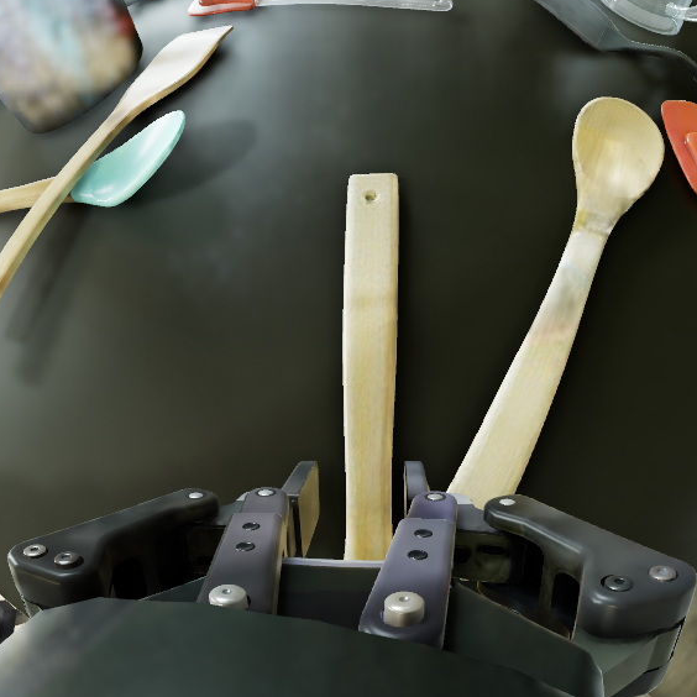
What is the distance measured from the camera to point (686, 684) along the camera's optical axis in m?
0.63

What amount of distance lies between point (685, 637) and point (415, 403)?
116.5cm

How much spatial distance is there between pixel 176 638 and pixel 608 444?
0.20m

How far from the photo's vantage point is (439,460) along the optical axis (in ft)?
0.57

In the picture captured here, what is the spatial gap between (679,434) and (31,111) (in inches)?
18.72

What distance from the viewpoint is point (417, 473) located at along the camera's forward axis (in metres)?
0.14

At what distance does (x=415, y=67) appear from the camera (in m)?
0.25

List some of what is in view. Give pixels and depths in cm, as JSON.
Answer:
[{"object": "silver holder", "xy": [29, 35], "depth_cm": 18.7}, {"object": "wooden fork", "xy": [365, 490], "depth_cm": 16.6}, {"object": "wooden spoon", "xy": [493, 459], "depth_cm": 16.3}]

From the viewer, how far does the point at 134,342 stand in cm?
20.5

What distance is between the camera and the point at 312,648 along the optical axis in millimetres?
22

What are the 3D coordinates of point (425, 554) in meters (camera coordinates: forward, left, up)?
(0.070, -0.013, -0.036)

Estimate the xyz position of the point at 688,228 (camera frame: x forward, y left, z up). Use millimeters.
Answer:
(199, -201, 74)

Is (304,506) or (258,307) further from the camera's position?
(258,307)

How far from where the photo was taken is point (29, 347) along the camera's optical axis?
212 millimetres

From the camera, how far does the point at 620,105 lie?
22.0 centimetres

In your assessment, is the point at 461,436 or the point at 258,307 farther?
the point at 258,307

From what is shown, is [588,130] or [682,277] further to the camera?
[588,130]

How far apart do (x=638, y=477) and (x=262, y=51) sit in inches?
14.18
